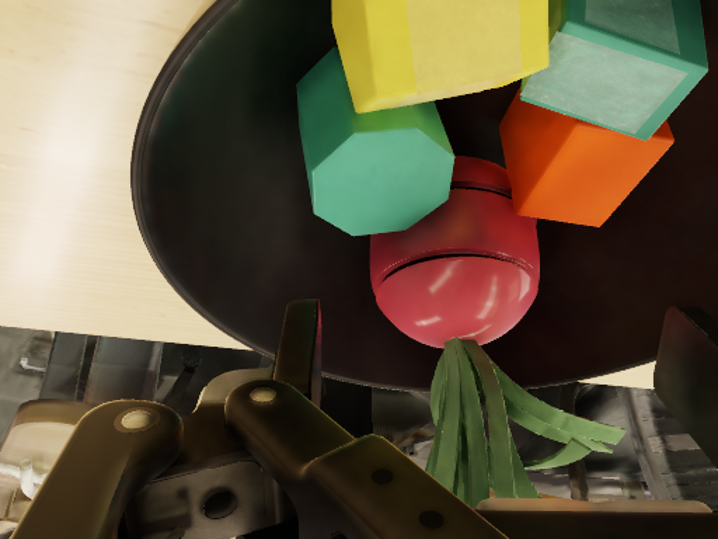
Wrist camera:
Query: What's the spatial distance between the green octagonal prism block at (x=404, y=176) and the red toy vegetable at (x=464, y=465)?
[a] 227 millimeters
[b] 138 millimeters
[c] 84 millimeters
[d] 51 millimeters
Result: [c] 84 millimeters
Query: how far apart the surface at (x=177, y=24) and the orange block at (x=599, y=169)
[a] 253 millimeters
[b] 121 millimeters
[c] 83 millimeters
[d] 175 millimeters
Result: [b] 121 millimeters
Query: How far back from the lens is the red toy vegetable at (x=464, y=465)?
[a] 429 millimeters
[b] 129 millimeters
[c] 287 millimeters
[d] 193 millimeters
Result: [d] 193 millimeters
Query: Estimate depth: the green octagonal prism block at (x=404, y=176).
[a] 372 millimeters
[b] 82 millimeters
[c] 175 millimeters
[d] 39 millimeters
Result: [c] 175 millimeters
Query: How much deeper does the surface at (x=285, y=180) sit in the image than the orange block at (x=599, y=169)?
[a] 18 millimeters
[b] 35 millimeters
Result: [b] 35 millimeters
